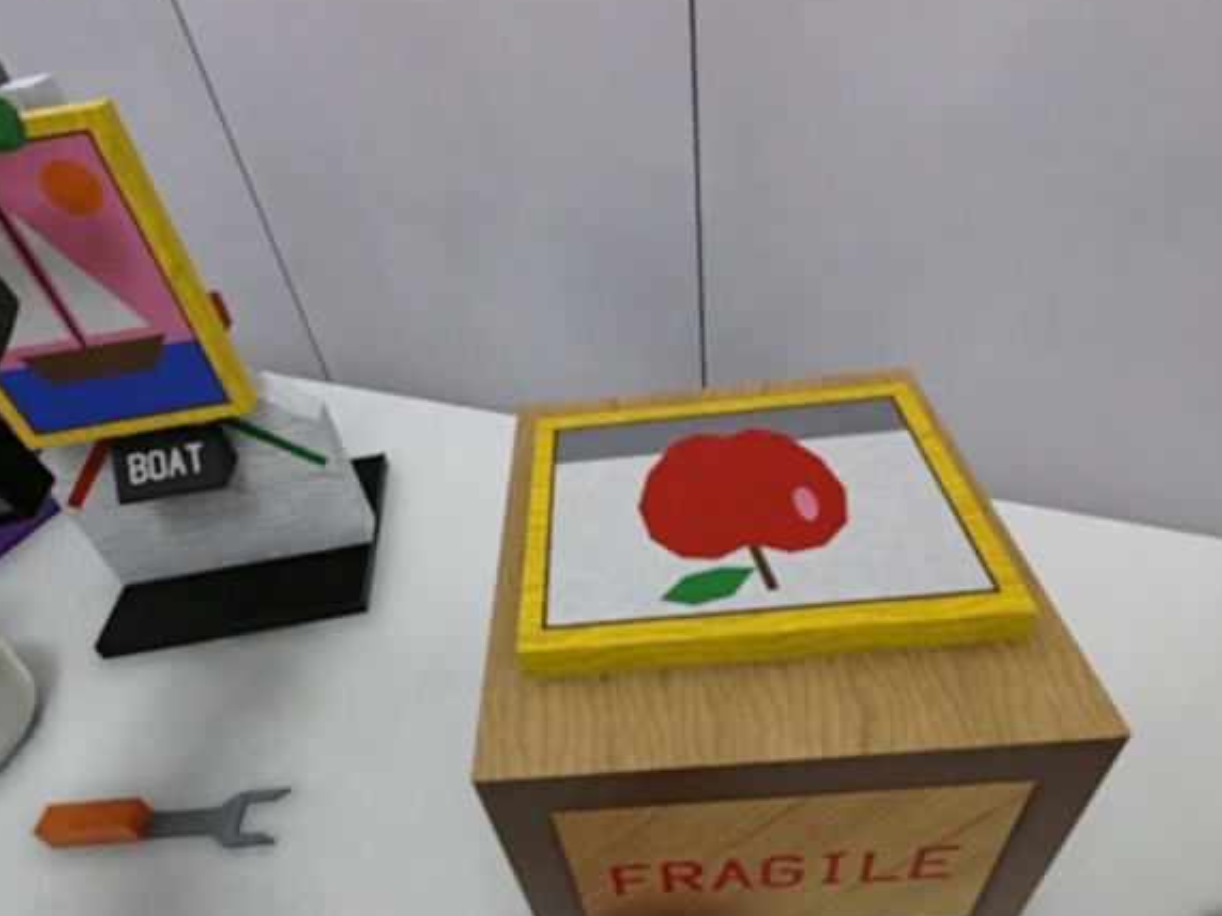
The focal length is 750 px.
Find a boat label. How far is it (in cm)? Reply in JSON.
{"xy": [144, 474], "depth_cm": 45.7}
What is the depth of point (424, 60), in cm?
49.8
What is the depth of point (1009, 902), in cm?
30.0
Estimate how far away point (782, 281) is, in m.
0.49
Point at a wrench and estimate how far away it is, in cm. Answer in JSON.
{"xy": [193, 822], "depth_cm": 40.5}
